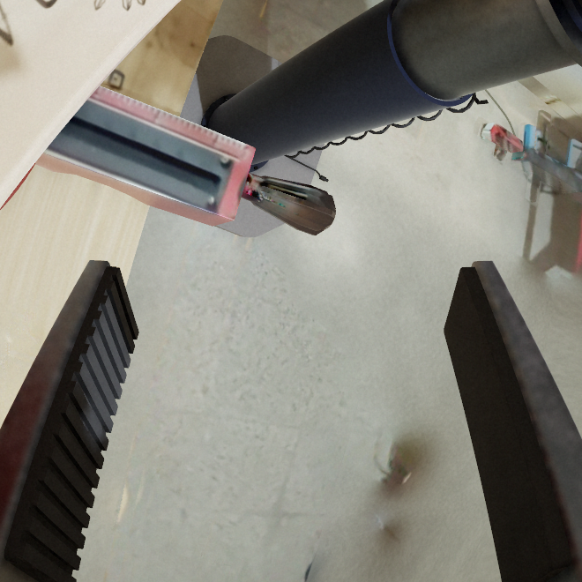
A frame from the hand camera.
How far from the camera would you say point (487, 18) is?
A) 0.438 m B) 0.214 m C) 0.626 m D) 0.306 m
A)
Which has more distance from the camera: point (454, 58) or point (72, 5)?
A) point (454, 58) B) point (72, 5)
A)
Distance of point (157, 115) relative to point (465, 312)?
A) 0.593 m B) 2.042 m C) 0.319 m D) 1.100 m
C)
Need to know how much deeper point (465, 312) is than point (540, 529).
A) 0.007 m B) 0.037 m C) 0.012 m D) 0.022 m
B)
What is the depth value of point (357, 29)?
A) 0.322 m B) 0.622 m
B)
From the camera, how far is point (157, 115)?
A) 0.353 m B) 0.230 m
A)
